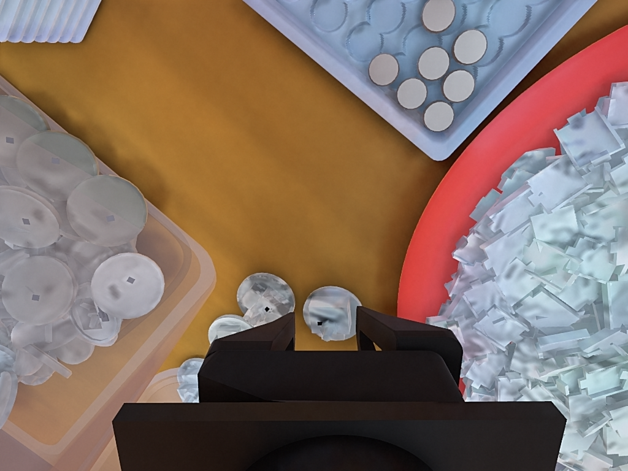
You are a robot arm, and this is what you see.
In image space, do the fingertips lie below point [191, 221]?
yes
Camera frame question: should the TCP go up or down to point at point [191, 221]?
up
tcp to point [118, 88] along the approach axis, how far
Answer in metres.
0.02
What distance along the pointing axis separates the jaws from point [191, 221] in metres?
0.02
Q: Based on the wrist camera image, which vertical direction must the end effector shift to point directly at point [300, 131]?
up
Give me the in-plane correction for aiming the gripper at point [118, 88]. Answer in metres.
left: 0.10, up: 0.11
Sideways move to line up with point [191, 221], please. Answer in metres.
left: 0.07
